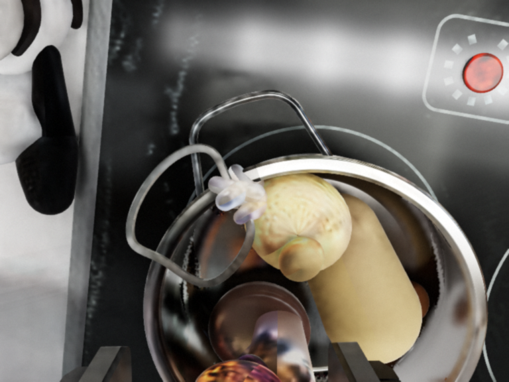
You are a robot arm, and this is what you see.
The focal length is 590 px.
distance, fingertips to point (454,371) = 6.8 centimetres
end effector tip to the yellow toy at (344,272) distance = 4.6 centimetres
camera depth of point (303,68) = 18.1 centimetres
lateral gap from the jaws to point (303,68) = Right by 2.3 centimetres
axial distance tip to point (266,3) = 4.1 centimetres
sideways offset of point (266,3) from fingertips = Right by 1.1 centimetres
